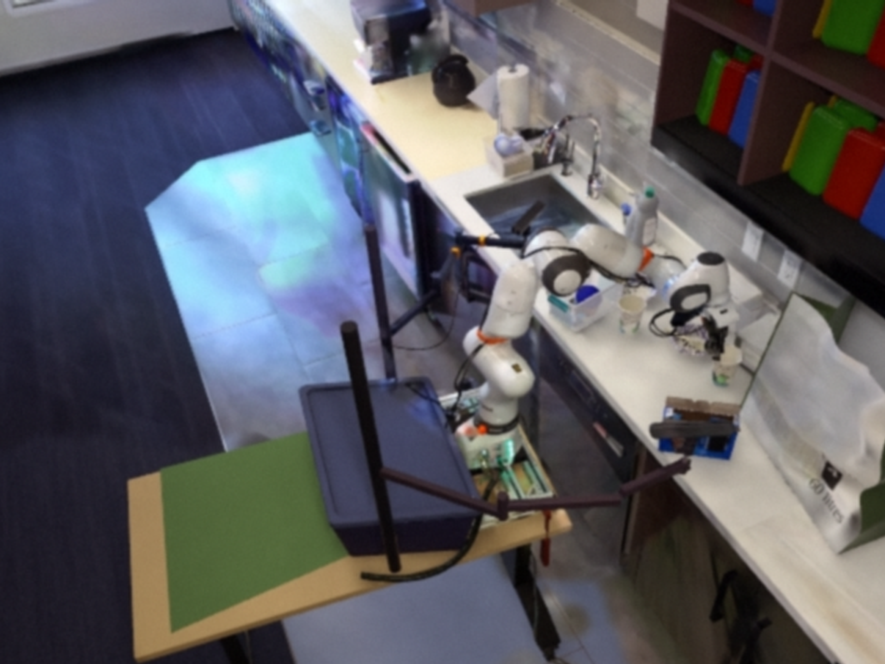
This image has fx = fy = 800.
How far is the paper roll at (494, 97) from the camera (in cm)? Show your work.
True size ≈ 25.9 cm
Edges: (469, 99), (528, 96)
Size in the image = √((528 - 469)² + (99 - 96)²) = 59 px
Distance from the camera = focal length · true size / size in the image = 800 · 25.9 / 59 = 351.2 cm
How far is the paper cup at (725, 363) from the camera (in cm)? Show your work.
True size ≈ 12.8 cm
Edges: (714, 385), (734, 347)
Size in the image = √((734 - 714)² + (385 - 347)²) = 43 px
Distance from the camera = focal length · true size / size in the image = 800 · 12.8 / 43 = 238.1 cm
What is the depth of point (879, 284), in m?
1.699
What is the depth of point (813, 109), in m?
1.929
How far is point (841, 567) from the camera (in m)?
1.964
